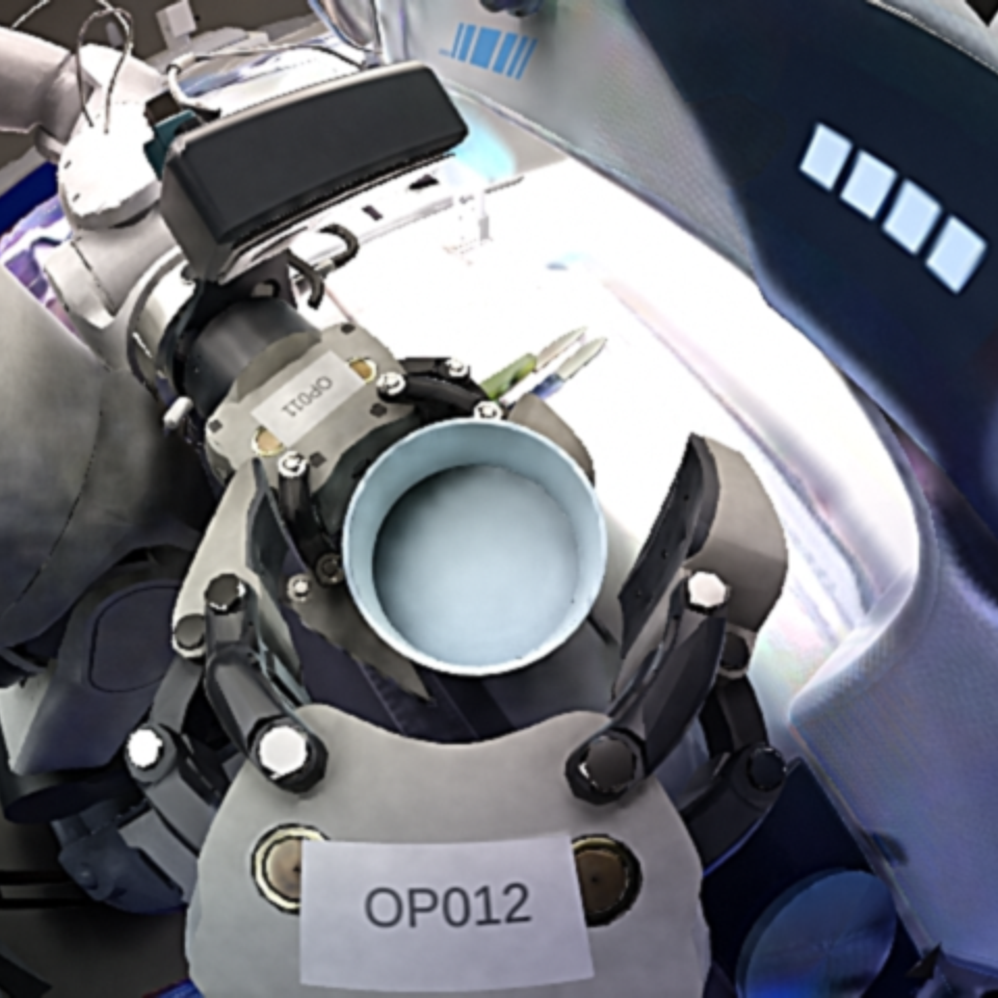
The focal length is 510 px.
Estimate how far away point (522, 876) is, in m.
0.05
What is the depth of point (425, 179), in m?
0.34
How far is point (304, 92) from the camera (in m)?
0.08
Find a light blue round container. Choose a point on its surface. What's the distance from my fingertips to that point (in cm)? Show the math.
Where the fingertips would meet: pixel (463, 453), depth ~ 13.2 cm
Light blue round container: pixel (489, 556), depth ~ 15.7 cm
Forward = object depth - fingertip depth = 15.7 - 13.2 = 2.5 cm
Right of the fingertips ~ 0.7 cm
Down from the fingertips ~ 2.9 cm
Straight-line distance = sqrt(forward**2 + right**2 + down**2) = sqrt(2.5**2 + 0.7**2 + 2.9**2) = 3.9 cm
